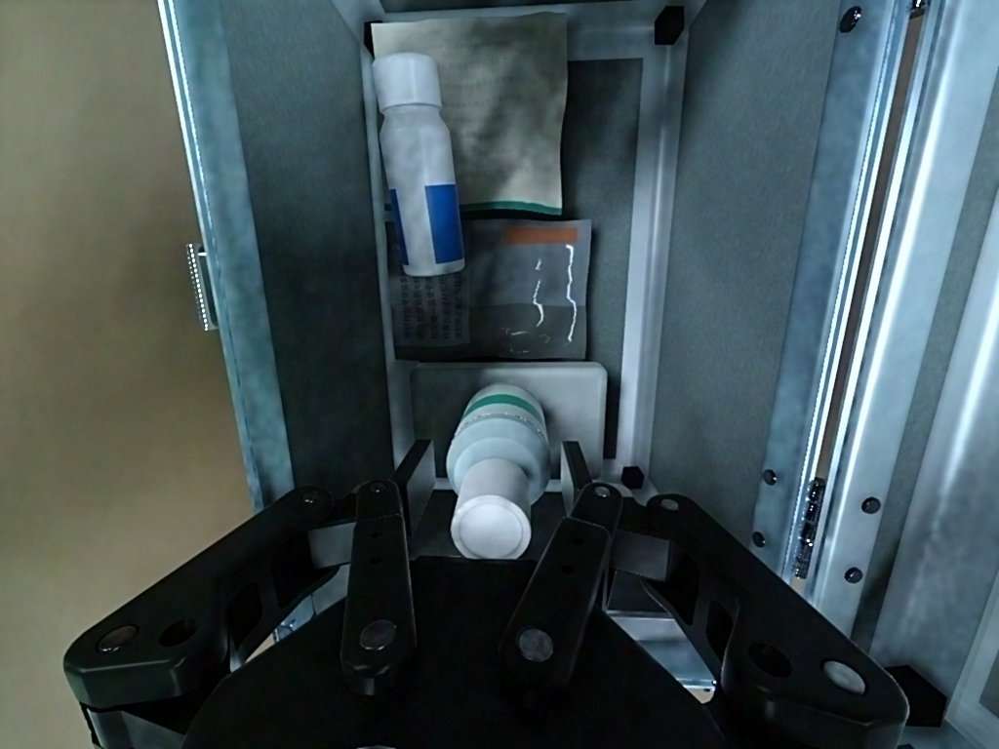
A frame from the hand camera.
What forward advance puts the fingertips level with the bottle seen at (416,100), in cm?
Approx. 1.2 cm.

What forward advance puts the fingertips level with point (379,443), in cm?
Approx. 3.2 cm.

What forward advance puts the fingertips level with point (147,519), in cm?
Approx. 6.5 cm.

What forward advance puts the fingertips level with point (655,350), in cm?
Approx. 5.7 cm.

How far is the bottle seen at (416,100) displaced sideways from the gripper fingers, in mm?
From here, 32 mm left.

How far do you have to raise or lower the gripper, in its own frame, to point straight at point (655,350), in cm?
Go 3.7 cm up.

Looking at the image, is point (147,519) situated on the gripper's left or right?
left

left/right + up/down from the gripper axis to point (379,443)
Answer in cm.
Shift 6.6 cm left and 1.0 cm down.

